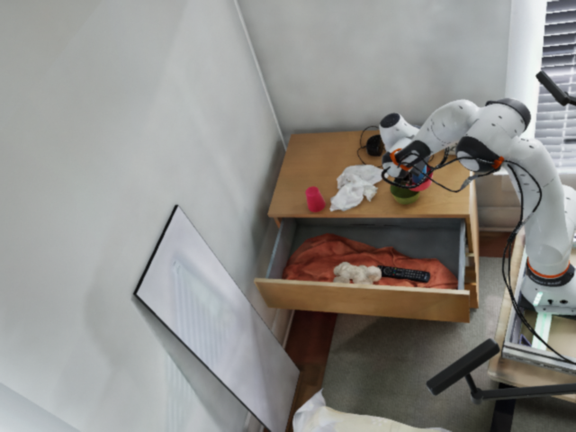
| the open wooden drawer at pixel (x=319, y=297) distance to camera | 7.1 feet |
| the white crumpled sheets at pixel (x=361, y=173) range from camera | 7.6 feet |
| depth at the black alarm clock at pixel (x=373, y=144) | 7.7 feet |
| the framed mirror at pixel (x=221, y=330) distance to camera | 6.6 feet |
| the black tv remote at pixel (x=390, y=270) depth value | 7.3 feet |
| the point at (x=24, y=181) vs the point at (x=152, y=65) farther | the point at (x=152, y=65) |
